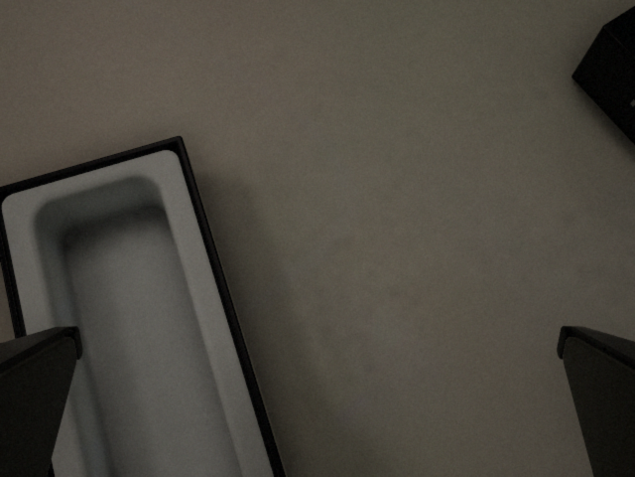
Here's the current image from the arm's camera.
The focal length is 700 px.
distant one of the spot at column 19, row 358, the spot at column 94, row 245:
the spot at column 94, row 245
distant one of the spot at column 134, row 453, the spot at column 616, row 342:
the spot at column 134, row 453
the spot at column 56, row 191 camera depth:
162 mm
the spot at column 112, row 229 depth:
177 mm
